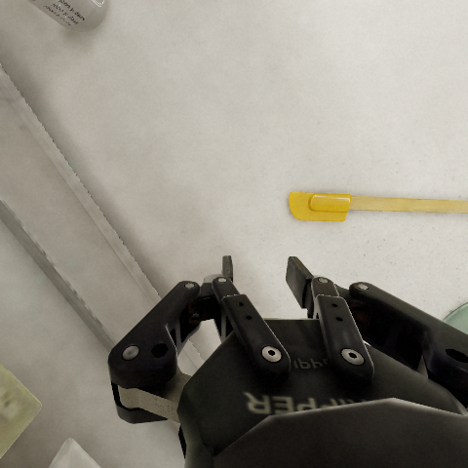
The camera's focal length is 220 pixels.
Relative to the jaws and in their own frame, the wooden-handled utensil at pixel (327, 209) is 98 mm right, 26 mm up and 106 mm forward.
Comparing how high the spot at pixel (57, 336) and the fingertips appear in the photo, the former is lower.
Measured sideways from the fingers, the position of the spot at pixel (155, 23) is 103 mm left.
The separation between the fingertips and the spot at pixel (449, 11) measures 292 mm.
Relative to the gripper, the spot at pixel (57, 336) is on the left.
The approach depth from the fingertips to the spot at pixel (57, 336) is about 19 mm.
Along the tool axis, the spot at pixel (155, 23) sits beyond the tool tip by 129 mm.
